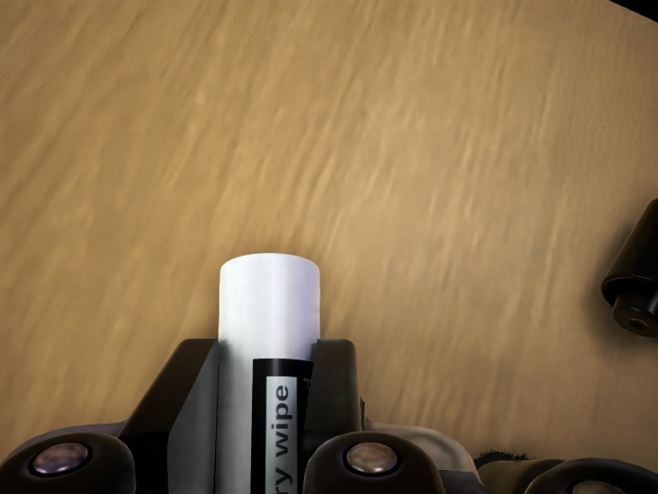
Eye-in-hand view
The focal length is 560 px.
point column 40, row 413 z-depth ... 11 cm
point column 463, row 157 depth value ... 14 cm
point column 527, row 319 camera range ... 12 cm
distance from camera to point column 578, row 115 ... 14 cm
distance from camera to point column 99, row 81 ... 15 cm
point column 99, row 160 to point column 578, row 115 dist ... 12 cm
